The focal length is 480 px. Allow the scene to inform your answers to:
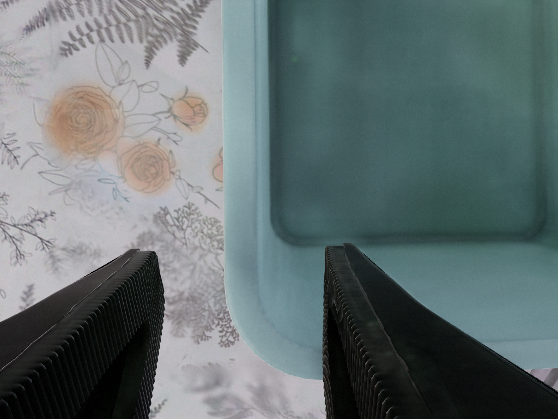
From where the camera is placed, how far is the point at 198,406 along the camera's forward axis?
27.0cm

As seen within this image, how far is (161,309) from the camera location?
0.098 m

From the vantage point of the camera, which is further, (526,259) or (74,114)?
(74,114)

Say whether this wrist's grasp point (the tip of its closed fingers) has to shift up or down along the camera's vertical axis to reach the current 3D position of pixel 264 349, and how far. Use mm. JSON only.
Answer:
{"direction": "down", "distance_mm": 22}

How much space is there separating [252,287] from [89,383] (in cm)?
6.6

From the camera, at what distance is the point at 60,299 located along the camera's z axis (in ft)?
0.221

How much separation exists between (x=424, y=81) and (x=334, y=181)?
0.079 metres

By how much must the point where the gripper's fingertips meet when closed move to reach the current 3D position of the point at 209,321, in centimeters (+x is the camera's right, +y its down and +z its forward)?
(-3.2, 4.8, 17.2)

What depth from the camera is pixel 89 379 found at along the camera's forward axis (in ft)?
0.204

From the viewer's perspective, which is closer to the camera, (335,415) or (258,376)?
(335,415)

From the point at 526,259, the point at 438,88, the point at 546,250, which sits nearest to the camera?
the point at 526,259

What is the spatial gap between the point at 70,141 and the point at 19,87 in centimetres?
3.9

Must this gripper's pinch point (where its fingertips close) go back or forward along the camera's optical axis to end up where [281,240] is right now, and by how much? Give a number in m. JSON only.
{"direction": "forward", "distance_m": 0.167}

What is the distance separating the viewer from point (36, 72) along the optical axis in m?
0.261

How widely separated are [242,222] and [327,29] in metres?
0.186

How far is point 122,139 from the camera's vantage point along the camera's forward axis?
0.266 metres

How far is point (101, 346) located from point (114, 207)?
211 millimetres

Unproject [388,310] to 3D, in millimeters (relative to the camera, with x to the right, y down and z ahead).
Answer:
(14, 13, 62)

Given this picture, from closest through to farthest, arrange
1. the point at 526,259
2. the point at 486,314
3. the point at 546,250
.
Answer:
1. the point at 486,314
2. the point at 526,259
3. the point at 546,250

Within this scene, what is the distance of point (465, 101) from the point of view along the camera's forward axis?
0.928ft

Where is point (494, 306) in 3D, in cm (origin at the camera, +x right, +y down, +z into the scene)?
(7.3, 3.3, 16.3)

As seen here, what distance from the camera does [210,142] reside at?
271mm

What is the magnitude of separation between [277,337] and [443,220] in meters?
0.185

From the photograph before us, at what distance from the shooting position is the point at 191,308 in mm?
270

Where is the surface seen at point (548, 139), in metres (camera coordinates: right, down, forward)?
(0.158, -0.041, 0.283)

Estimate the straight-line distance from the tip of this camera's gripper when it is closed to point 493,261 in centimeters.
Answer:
17.4

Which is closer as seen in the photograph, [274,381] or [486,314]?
[486,314]
